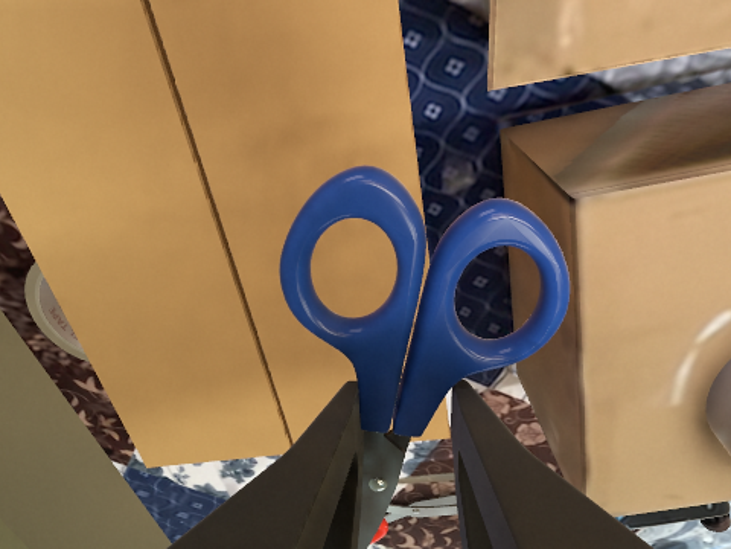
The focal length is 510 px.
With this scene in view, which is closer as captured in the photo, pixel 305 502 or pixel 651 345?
pixel 305 502

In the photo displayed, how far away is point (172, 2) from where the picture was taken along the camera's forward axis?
0.517 ft

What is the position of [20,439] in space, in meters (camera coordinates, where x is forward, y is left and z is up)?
(1.538, 1.017, -0.488)

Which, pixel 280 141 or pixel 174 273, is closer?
pixel 280 141

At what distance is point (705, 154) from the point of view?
7.55 inches

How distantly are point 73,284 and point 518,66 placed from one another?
187mm

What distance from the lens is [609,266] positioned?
7.79 inches

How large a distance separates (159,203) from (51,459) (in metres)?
1.740

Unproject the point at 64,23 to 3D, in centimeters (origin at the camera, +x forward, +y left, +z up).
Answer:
(16.2, 9.4, 7.8)

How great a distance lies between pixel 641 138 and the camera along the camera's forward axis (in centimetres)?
22.6

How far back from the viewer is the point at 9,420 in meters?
1.501

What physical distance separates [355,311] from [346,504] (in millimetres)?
115

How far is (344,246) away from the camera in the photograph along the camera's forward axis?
0.194 metres

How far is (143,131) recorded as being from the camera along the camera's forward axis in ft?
0.581

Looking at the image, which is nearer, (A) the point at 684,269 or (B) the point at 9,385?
(A) the point at 684,269

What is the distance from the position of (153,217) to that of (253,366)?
0.076 metres

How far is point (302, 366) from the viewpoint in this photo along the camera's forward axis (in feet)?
0.733
